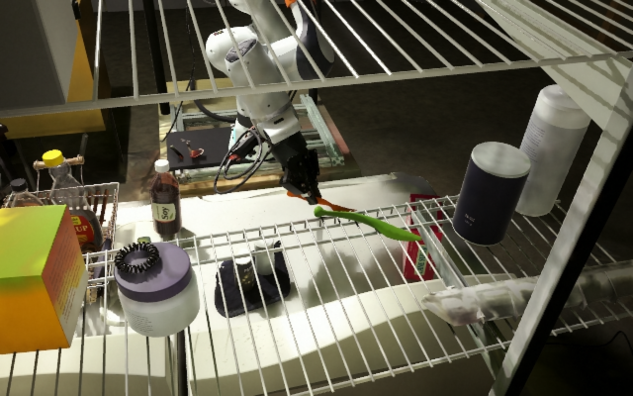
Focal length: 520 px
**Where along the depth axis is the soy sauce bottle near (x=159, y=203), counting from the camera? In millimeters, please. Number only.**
1156

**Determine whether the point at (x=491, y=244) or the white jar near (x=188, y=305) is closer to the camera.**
white jar near (x=188, y=305)

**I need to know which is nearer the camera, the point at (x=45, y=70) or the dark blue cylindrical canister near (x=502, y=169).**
point at (x=45, y=70)

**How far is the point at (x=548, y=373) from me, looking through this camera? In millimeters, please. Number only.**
2022

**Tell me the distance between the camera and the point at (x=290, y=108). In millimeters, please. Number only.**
997

